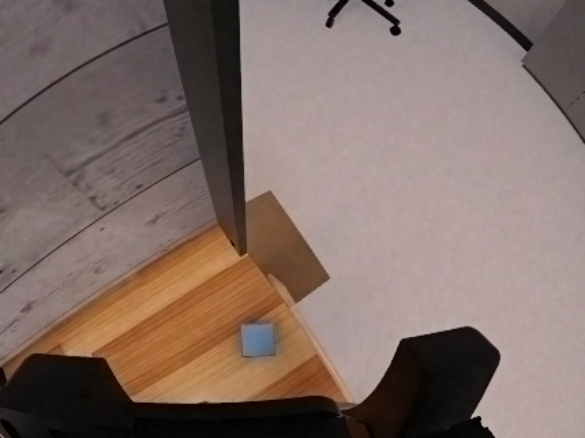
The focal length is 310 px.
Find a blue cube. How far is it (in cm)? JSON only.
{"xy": [251, 340], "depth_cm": 25.9}
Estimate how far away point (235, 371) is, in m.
0.279
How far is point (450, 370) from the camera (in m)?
0.044
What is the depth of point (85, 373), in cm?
4.5
